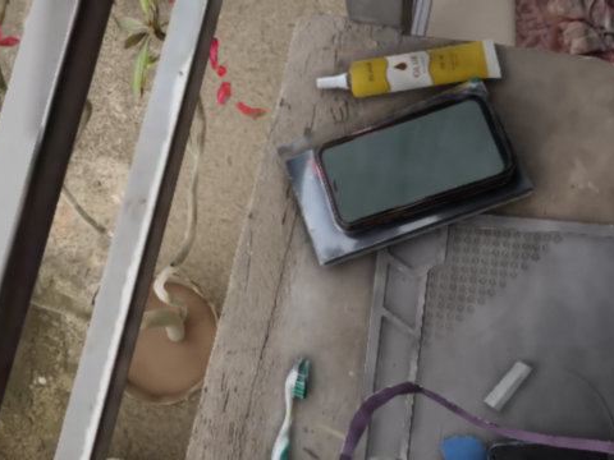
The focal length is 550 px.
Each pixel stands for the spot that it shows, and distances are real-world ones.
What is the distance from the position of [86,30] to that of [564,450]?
0.426m

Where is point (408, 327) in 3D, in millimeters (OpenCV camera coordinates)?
(83, 80, 457)

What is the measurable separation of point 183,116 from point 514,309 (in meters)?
0.297

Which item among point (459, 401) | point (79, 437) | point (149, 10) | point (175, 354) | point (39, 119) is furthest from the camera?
point (175, 354)

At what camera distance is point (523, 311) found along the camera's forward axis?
44.8 centimetres

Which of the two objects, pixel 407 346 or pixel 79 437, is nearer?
pixel 79 437

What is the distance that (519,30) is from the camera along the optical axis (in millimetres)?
1047

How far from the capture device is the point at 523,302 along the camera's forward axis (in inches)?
17.68

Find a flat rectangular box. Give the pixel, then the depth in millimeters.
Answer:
(312,201), 473 millimeters

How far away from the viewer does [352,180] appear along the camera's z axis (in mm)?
458

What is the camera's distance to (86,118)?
0.444m

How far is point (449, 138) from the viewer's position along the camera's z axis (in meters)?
0.453

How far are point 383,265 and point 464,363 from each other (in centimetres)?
10.1

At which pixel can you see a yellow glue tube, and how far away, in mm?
[447,70], 471 mm

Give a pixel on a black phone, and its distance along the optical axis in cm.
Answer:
(443, 138), 45.4 cm

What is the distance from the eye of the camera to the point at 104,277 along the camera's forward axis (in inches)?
14.15

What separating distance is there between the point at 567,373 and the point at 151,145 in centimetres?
35.6

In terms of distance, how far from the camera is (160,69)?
378mm

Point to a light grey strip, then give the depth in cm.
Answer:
[504, 387], 43.9 cm

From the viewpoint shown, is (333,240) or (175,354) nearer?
(333,240)

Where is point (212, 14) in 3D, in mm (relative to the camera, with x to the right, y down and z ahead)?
(-68, -156, 393)
